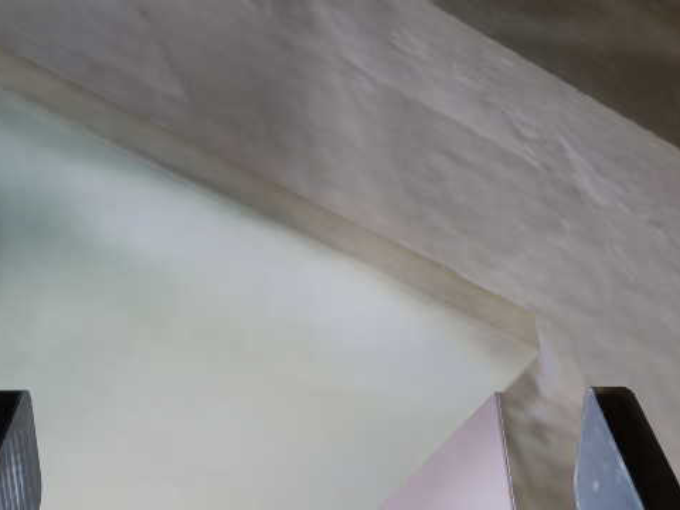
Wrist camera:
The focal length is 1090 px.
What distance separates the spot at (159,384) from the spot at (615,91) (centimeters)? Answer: 30.8 cm
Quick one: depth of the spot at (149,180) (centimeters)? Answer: Estimated at 24.3 cm.
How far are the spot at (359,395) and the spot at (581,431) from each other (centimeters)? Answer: 11.7 cm or so.
